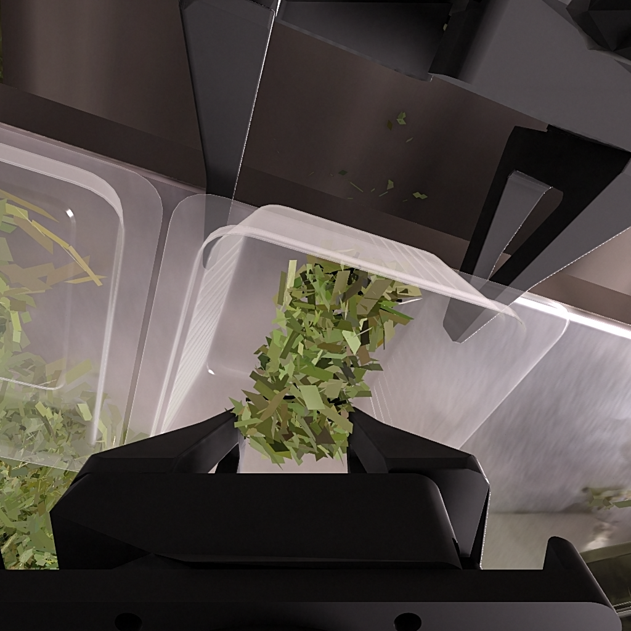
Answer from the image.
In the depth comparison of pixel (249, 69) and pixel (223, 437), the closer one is pixel (249, 69).
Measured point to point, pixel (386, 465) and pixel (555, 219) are 93 mm apart.
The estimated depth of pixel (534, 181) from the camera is 184 mm.
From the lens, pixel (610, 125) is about 128 mm away.
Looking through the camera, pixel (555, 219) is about 150 mm away.
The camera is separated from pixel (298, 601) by 73 mm.
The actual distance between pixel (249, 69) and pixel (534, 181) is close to 114 mm.
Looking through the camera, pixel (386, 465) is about 102 mm away.
